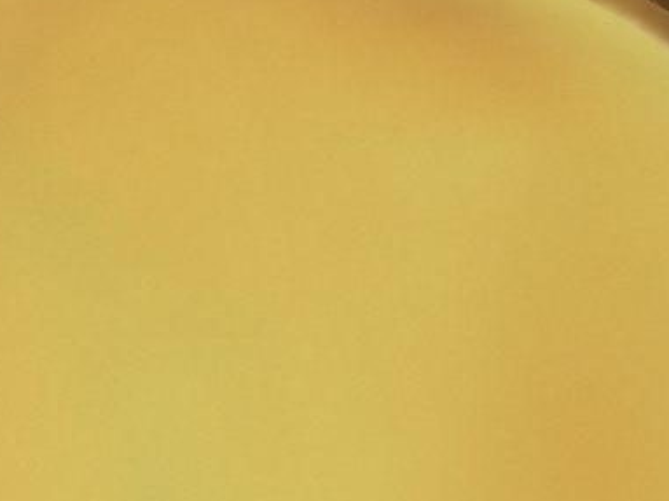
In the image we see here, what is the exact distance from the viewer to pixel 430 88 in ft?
0.296

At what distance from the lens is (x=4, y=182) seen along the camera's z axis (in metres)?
0.081

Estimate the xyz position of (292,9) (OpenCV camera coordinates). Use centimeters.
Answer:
(-0.4, -2.0, 9.7)

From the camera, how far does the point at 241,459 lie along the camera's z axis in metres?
0.067

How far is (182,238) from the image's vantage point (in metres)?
0.078

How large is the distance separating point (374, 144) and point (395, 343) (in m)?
0.019

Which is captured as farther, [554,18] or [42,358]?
[554,18]

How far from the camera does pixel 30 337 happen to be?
0.072m

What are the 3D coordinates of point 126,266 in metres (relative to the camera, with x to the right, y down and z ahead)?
(-0.014, 0.001, 0.076)

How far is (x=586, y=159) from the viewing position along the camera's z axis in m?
0.085

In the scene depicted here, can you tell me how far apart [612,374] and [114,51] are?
4.6cm

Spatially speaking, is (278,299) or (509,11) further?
(509,11)

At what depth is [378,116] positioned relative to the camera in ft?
0.287

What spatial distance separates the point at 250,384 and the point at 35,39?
39 millimetres

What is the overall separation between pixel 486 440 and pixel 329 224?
0.019 meters

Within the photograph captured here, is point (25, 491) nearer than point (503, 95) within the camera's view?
Yes

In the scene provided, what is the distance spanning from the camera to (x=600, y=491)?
0.066 metres

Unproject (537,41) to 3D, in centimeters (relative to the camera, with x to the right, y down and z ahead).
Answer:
(1.6, -1.7, 9.5)

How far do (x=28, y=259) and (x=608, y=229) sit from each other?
1.55 inches

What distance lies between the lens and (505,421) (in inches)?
2.73
